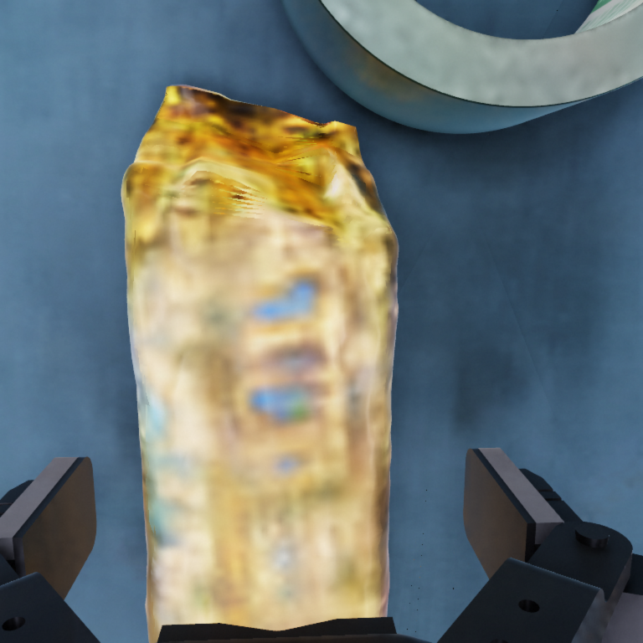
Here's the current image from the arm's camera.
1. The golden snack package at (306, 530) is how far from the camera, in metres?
0.129
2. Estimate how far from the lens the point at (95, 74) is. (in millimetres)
155
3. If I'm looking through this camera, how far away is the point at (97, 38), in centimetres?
15.4
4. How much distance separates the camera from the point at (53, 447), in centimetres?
17.2
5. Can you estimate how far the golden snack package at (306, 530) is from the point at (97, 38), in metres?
0.126
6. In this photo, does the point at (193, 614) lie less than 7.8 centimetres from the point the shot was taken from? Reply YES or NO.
NO
